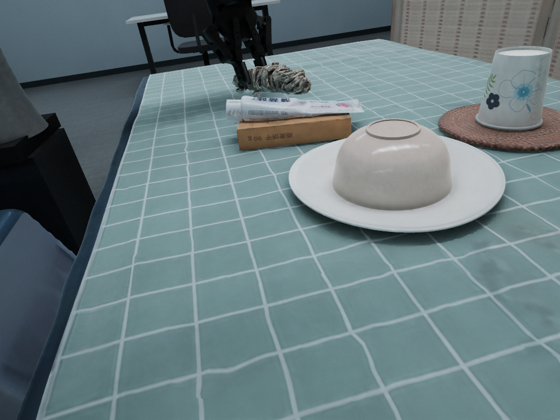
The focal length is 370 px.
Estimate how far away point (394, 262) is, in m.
0.28
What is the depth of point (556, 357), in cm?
20.0
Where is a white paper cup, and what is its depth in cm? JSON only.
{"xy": [506, 81], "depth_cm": 41.7}
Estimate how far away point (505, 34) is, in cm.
98.1
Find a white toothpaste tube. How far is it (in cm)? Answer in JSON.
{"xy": [286, 107], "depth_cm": 48.7}
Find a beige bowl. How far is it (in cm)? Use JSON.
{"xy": [409, 173], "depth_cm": 31.5}
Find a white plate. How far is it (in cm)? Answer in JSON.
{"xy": [485, 189], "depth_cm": 32.7}
